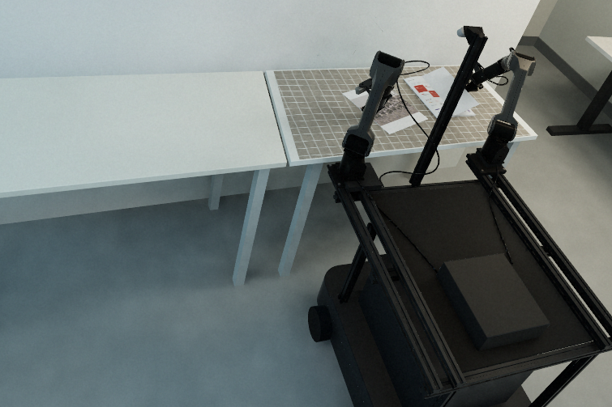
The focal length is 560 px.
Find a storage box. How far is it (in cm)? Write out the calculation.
Position in the image: (491, 283)
Edge pixels: (470, 258), (516, 342)
Apparent size = sqrt((516 - 470)^2 + (342 - 258)^2) = 96 px
Actual size ≈ 26.9 cm
Distance = focal length * actual size / apparent size = 560 * 26.9 / 96 = 156.9 cm
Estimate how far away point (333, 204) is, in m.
2.910
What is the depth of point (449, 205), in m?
2.010
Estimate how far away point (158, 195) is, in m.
2.597
